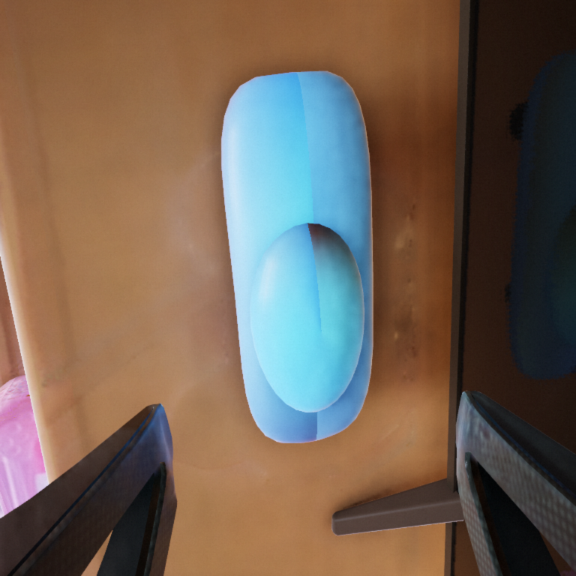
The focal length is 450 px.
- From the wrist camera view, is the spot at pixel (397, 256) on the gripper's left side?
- Nope
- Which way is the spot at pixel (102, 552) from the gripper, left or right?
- Left
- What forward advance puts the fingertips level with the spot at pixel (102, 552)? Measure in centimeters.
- 4.4 cm
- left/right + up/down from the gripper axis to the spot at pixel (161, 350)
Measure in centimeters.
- 5.3 cm left; 3.1 cm down
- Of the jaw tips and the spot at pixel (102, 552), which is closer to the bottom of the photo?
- The spot at pixel (102, 552)
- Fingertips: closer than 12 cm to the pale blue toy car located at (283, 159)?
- Yep
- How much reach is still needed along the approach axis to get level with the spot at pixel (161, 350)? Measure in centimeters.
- 6.8 cm
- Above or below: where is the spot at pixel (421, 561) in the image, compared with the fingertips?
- Below
